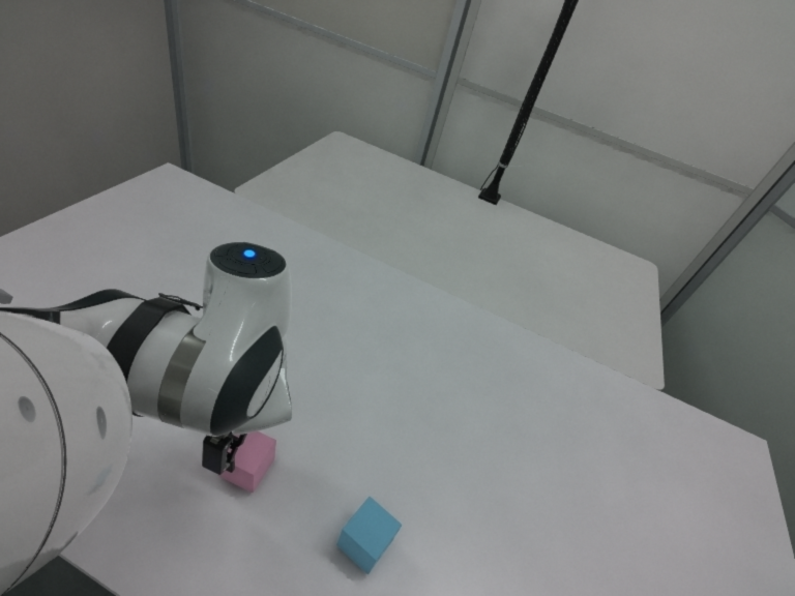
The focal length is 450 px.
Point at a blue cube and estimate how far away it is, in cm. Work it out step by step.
Location: (360, 539)
Edge pixels: (350, 557), (388, 512)
Size in pixels = sqrt((388 - 350)**2 + (557 - 512)**2) = 59 px
Real size ~ 8.2 cm
Depth = focal length * real size / size in pixels = 450 * 8.2 / 59 = 62.5 cm
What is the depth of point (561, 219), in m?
1.538
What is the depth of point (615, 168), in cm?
138.0
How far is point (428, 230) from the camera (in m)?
1.294
